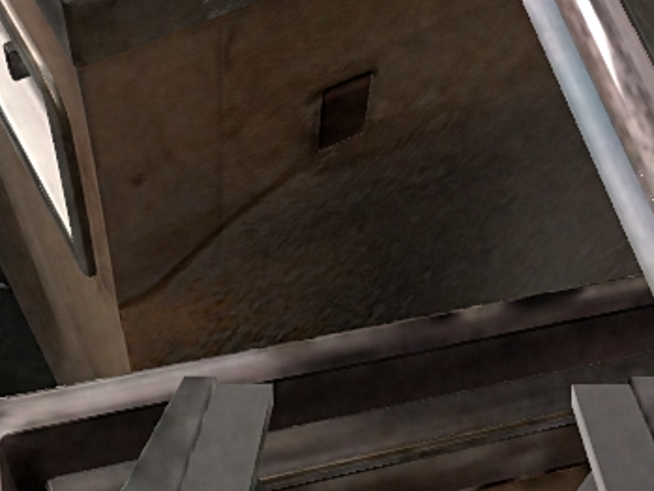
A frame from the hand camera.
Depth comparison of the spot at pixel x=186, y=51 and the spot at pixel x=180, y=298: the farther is the spot at pixel x=180, y=298.
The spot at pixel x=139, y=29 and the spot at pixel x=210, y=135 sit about 10 centimetres from each other.
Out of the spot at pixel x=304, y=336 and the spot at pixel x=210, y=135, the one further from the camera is the spot at pixel x=304, y=336.
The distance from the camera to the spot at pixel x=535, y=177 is 85 centimetres.
